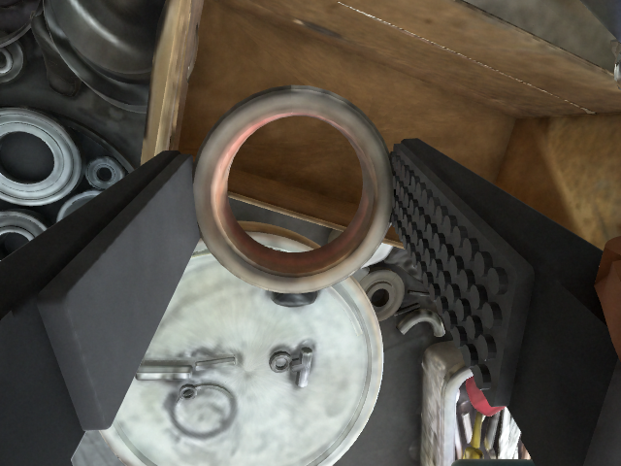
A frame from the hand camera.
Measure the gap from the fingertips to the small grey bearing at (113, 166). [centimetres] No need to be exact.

It's 15 centimetres.

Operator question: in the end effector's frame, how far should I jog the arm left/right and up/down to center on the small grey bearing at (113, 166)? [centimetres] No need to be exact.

The gripper should go 9 centimetres left and 3 centimetres down.

